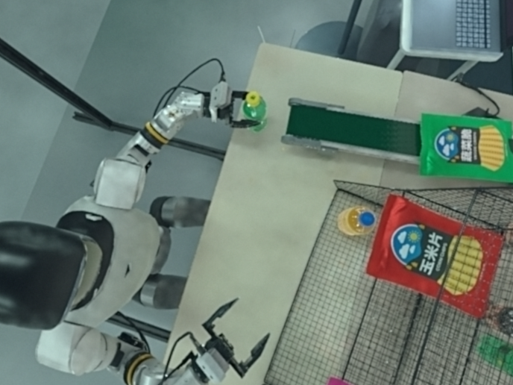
1. What is the direct line distance between the green chip bag at (464,140) and the green conveyor at (309,124) (cm)? Leave out the unit.
34.5
2. Depth to the green chip bag at (464,140), please. Give it in cm. Leave out the unit.
72.0
3. How wide must the gripper open to fit around the green chip bag at (464,140) (cm)? Leave out the unit.
19.9
4. Is the full orange soda bottle at (352,224) farther from the camera than the green conveyor at (309,124), or is it the other way around?
green conveyor
